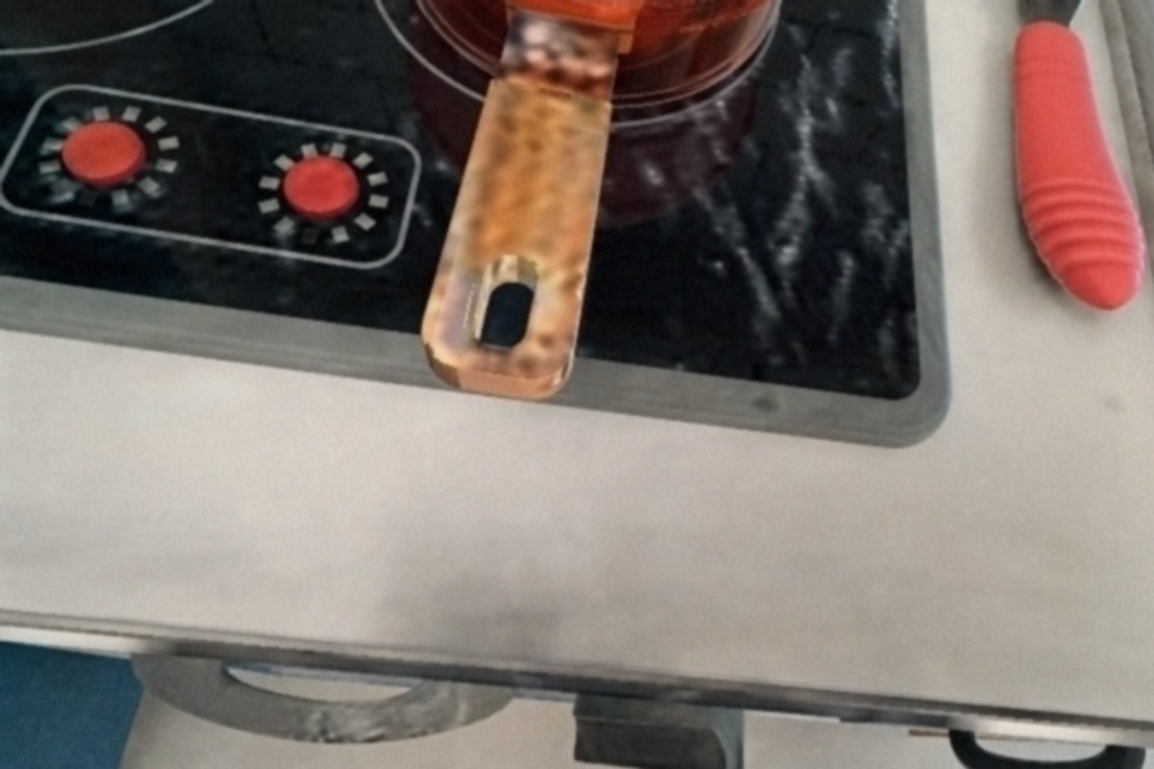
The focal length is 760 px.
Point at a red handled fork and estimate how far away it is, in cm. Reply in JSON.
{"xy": [1085, 235], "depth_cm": 14.7}
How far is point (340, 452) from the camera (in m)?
0.126
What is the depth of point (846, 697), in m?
0.089
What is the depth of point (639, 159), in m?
0.152
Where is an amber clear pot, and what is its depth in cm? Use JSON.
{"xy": [526, 150], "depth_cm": 11.7}
